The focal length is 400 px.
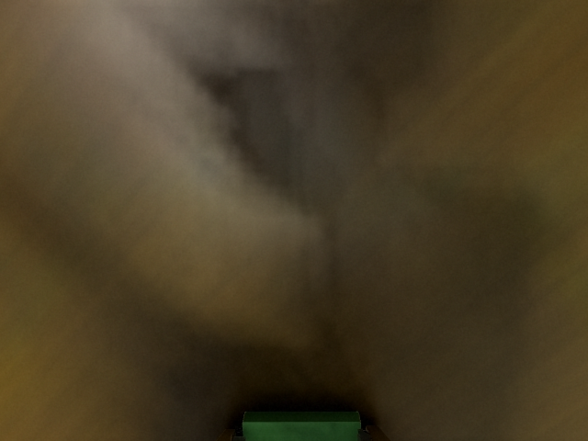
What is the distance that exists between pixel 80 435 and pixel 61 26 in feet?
0.280

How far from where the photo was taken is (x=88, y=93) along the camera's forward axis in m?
0.069

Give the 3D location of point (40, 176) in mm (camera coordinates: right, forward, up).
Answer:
(-46, 73, 8)

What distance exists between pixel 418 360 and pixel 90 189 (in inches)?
2.86

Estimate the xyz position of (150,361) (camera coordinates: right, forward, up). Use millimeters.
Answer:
(-30, 85, -30)

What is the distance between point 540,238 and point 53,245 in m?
0.092

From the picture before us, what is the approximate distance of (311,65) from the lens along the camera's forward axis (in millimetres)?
67

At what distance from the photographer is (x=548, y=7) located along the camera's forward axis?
6.3 cm

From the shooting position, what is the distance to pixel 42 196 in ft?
0.245

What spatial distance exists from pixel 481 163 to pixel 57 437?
0.107 meters

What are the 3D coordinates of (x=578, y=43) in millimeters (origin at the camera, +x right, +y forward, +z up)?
(45, 65, 28)

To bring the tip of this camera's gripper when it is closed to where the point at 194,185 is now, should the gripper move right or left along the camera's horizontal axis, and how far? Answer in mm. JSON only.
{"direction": "left", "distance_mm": 20}

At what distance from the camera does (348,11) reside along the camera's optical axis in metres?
0.064

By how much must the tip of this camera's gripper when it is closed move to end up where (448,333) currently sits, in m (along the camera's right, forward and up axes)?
(0.029, -0.008, 0.028)

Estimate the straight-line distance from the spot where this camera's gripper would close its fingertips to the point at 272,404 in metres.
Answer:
0.013

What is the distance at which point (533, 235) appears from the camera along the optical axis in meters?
0.075

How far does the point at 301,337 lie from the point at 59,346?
0.051 meters

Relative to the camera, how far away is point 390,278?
7.8cm

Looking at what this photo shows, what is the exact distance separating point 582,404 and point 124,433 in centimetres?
10.0

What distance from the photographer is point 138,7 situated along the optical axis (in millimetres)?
65

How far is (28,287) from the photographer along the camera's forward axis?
0.264ft
